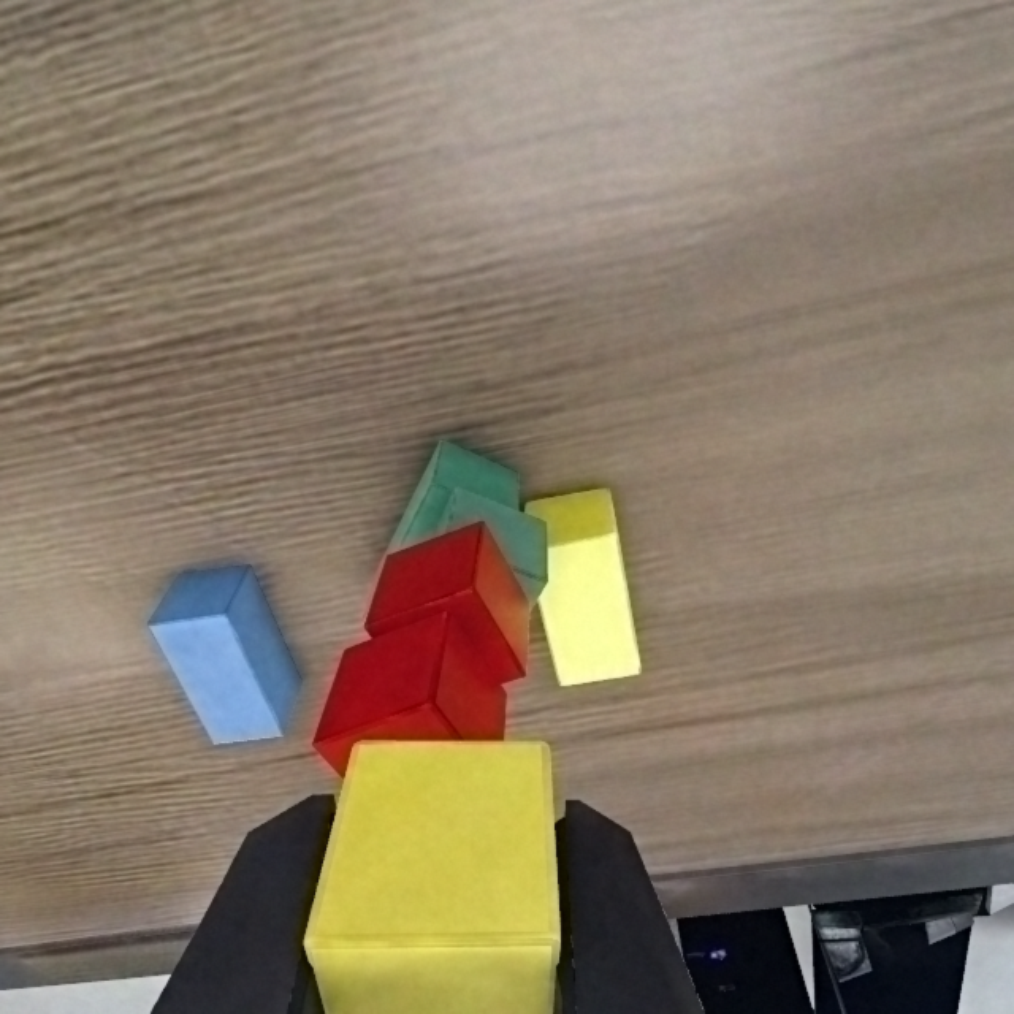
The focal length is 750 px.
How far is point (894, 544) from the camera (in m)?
0.26
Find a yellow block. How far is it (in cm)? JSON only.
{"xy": [458, 819], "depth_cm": 9.4}
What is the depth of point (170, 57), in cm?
19.0
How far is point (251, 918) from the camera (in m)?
0.09
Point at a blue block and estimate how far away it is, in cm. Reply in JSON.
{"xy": [252, 674], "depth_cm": 26.3}
